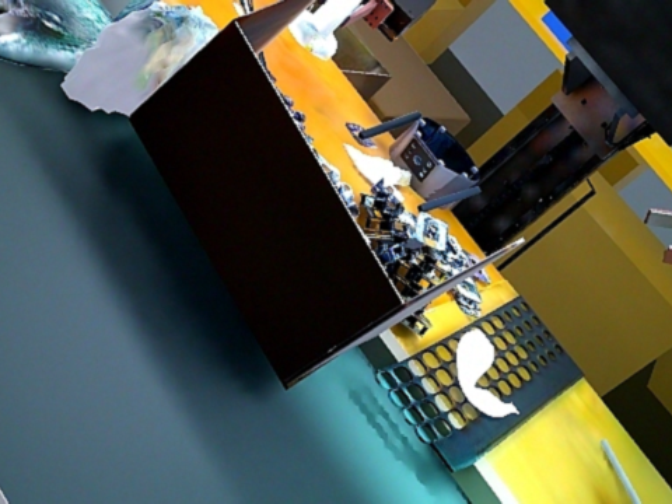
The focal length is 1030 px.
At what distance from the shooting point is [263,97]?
0.885m

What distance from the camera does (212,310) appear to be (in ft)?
2.974

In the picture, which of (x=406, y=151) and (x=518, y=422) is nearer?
(x=518, y=422)

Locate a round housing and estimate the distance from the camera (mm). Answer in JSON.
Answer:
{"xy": [450, 182], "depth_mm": 1400}

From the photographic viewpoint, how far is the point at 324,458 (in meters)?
0.882

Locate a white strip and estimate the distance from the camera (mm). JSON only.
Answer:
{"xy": [471, 347], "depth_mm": 1176}

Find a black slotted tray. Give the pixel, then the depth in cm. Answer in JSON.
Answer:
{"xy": [536, 395], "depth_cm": 123.3}

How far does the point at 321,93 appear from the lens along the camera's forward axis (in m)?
1.403

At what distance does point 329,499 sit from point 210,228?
25.5 cm

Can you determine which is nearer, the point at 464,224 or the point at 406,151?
the point at 406,151

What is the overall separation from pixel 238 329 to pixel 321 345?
0.105 m

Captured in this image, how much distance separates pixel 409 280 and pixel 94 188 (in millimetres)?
386

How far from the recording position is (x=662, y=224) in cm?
121.2

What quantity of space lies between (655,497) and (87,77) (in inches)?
34.05

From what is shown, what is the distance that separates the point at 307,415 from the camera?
2.976 ft

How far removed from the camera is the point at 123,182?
93.8 centimetres

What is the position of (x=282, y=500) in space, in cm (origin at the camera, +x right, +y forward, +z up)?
(-4.2, 80.3, -19.4)

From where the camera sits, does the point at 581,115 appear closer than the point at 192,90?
No

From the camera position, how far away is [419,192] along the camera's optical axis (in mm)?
1410

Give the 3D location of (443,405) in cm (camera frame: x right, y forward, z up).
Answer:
(10.8, 104.7, -15.5)
